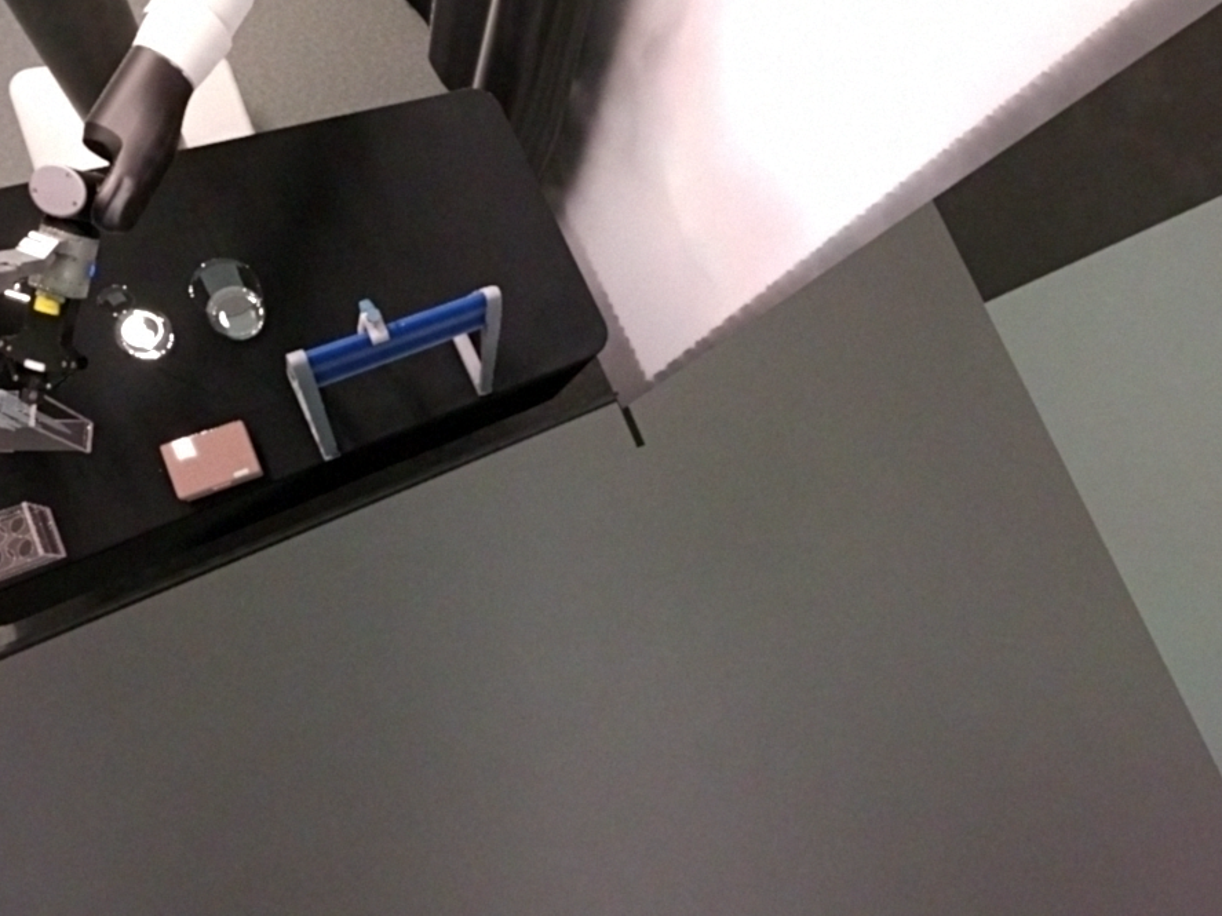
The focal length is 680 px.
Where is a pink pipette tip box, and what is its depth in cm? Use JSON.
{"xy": [193, 467], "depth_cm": 100.4}
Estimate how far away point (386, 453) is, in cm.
130.6
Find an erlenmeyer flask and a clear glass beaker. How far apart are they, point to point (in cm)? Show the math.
Erlenmeyer flask: pixel (152, 335), depth ≈ 102.2 cm
Clear glass beaker: pixel (234, 303), depth ≈ 110.6 cm
Gap in the image plane ≈ 10.3 cm
Depth gap = 110.6 − 102.2 = 8.4 cm
Straight-line distance = √(gap in the image plane² + depth gap²) = √(10.3² + 8.4²) = 13.3 cm
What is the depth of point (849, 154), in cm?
105.9
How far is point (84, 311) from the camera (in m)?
1.059
